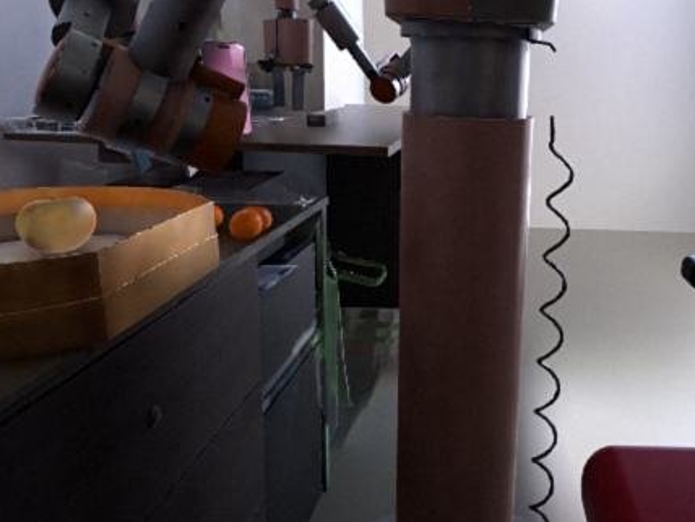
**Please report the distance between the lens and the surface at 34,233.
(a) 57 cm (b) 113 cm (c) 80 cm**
(c)

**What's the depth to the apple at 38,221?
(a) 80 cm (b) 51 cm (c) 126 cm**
(a)

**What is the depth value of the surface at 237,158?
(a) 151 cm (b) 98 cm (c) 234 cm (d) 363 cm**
(a)

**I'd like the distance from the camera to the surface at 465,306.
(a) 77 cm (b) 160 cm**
(a)

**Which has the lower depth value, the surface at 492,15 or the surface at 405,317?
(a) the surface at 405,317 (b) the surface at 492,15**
(b)

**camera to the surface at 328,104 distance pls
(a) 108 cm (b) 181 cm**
(b)

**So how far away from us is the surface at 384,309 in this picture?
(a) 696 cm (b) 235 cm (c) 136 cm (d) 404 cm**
(b)

